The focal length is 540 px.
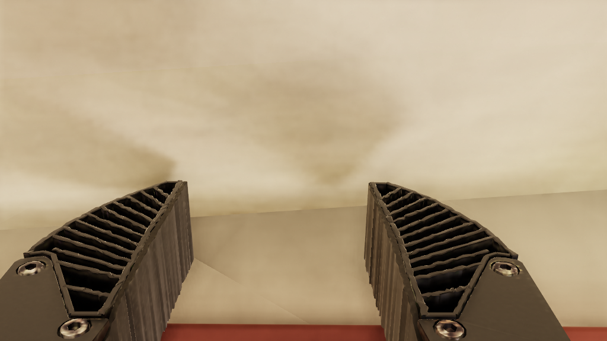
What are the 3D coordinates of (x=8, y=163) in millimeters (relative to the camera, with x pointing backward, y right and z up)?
(-152, -83, 2)

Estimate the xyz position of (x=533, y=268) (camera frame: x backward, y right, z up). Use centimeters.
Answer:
(-19.0, 8.0, -3.4)

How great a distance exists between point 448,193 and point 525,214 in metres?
0.03

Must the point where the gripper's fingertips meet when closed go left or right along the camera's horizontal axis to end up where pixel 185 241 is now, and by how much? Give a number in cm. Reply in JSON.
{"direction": "left", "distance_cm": 2.6}

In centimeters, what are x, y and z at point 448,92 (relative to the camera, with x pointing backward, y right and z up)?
(-13.5, 3.6, 2.0)

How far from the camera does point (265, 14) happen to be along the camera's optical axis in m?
0.10

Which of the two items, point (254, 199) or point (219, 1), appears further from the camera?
point (254, 199)

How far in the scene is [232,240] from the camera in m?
0.20

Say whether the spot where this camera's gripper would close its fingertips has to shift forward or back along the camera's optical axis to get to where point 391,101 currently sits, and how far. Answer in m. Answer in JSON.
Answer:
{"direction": "back", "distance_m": 0.023}

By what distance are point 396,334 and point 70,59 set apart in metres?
0.09

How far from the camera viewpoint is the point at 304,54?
117mm

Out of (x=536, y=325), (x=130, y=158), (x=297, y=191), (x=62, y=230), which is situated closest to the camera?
(x=536, y=325)

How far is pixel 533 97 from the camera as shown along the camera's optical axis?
0.460 ft

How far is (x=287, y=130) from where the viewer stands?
14.6cm

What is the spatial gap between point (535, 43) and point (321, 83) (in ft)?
0.16

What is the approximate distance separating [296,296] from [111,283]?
0.09m

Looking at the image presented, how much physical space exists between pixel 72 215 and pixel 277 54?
0.367 ft

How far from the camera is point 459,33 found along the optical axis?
0.376 feet

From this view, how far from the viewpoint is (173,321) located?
0.599 feet

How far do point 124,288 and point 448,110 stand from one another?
9.1 centimetres

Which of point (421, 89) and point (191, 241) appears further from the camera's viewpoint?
point (191, 241)

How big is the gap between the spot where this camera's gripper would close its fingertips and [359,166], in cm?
3.1

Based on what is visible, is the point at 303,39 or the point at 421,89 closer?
the point at 303,39

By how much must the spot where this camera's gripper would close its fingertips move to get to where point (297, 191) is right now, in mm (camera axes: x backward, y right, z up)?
(-24, 5, 7)

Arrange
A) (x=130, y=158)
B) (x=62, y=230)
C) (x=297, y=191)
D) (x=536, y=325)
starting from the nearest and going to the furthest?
(x=536, y=325) < (x=62, y=230) < (x=130, y=158) < (x=297, y=191)

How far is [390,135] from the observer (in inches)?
6.02

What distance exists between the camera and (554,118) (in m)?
0.15
